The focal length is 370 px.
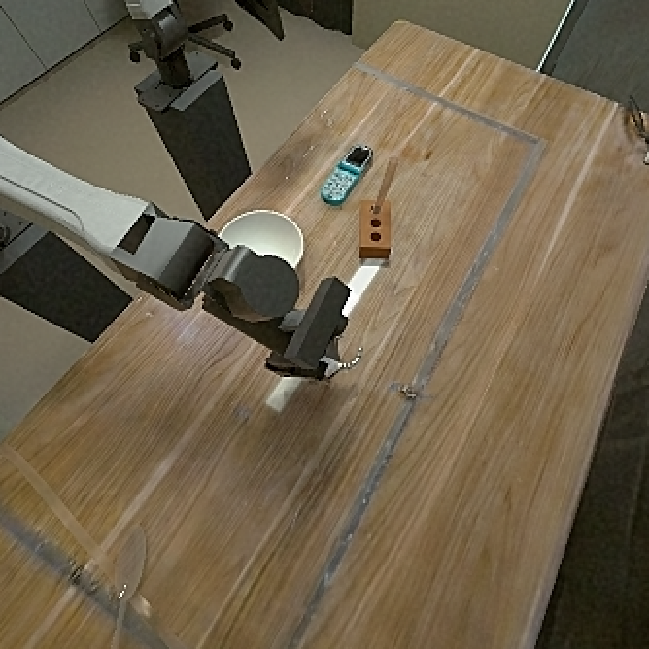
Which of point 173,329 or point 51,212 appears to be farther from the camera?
point 173,329

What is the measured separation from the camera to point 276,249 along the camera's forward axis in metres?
0.65

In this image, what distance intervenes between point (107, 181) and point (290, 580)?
1.99 meters

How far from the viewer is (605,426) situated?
1.766 feet

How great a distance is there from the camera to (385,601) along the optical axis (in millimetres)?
472

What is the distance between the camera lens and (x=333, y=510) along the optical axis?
511mm

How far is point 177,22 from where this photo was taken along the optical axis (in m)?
0.71

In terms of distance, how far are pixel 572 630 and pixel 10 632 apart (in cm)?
66.7

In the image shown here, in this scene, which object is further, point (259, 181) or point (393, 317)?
point (259, 181)

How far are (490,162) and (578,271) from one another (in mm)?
279

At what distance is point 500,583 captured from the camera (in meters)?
0.47

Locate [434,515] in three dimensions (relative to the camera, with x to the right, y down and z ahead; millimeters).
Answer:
(152, 257, 502)

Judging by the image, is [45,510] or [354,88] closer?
[45,510]

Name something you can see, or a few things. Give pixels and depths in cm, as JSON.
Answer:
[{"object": "teal flip phone", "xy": [344, 177], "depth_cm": 69.2}, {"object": "orange brown block", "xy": [374, 249], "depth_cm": 61.9}]

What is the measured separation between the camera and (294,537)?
0.50 m

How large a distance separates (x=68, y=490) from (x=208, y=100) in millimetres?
806

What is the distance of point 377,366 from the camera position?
1.899ft

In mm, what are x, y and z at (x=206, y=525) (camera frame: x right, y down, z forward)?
(-152, 264, 513)
